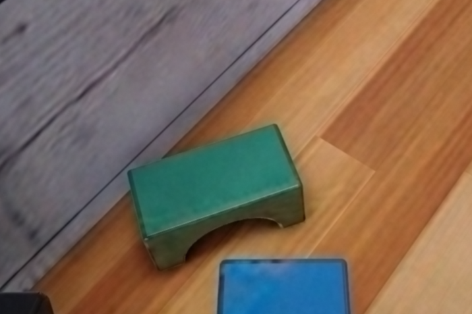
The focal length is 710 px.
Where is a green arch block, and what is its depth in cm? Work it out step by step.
Pixel: (193, 201)
Opposite edges: (138, 222), (296, 170)
Apparent span = sqrt((296 - 138)^2 + (222 - 170)^2) = 166 px
True span ≈ 6.0 cm
Distance from the camera = focal length * true span / apparent span = 710 * 6.0 / 166 = 25.7 cm
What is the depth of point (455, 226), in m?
0.28
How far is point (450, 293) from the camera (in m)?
0.26
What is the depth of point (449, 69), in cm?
32.8
